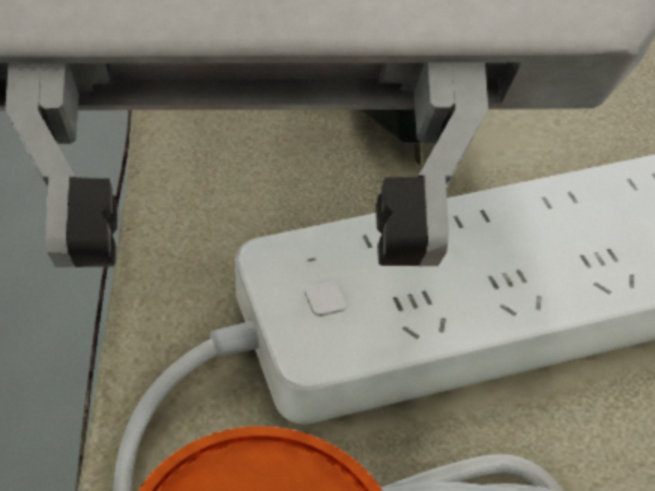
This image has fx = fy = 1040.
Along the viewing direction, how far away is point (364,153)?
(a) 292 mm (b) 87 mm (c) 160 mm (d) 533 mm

(d) 533 mm

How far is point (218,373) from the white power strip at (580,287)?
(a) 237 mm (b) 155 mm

(b) 155 mm

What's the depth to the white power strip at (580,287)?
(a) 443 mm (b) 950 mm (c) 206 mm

(a) 443 mm

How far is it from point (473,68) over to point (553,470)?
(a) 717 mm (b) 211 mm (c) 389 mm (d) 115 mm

(b) 211 mm

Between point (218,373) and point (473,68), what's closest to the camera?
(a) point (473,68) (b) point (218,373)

(a) point (473,68)

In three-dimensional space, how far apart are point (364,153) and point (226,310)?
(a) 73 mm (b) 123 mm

(b) 123 mm

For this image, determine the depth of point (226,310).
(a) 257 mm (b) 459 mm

(b) 459 mm

